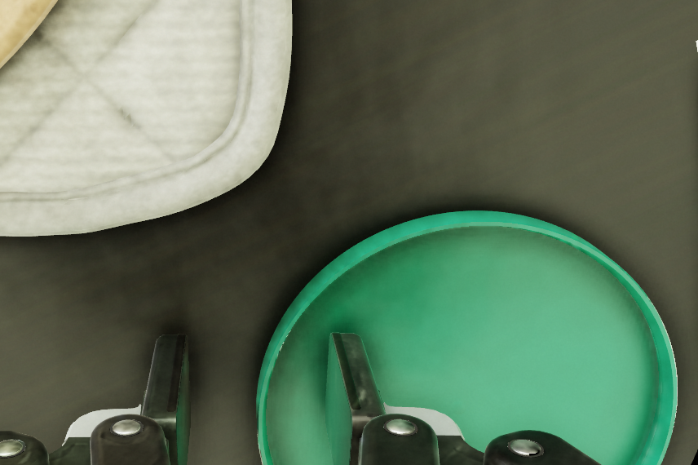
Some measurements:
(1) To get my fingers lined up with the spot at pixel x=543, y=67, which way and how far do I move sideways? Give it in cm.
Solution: 5.4 centimeters right
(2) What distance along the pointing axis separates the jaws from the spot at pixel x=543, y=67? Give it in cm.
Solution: about 0.5 centimeters
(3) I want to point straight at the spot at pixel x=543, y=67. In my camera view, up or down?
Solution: up
